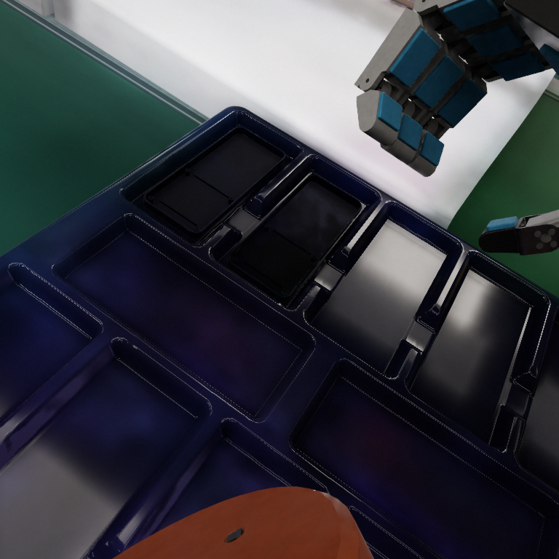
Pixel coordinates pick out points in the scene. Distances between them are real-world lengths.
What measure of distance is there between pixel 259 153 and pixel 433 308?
7.67 inches

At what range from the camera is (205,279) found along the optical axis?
33.6 centimetres

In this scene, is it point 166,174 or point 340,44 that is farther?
point 340,44

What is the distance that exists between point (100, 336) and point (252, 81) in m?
0.275

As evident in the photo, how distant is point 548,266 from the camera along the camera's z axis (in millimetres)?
484

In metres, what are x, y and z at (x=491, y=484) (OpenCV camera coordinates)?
(0.128, 0.124, 0.301)

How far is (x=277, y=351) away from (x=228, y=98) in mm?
250

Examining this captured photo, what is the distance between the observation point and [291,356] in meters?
0.320

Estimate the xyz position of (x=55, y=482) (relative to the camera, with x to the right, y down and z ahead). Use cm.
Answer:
(-11.1, 10.0, 24.5)

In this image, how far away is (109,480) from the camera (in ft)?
0.825

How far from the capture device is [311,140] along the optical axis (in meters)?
0.428

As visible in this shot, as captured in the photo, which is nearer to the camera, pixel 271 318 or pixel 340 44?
pixel 271 318

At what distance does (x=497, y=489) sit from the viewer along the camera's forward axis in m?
0.299

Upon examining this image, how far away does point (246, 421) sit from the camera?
275 millimetres

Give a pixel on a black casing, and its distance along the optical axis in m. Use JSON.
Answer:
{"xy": [319, 223], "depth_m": 0.394}

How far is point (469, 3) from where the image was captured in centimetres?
28.9

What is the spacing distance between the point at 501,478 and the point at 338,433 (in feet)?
0.339

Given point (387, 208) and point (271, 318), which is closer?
point (271, 318)
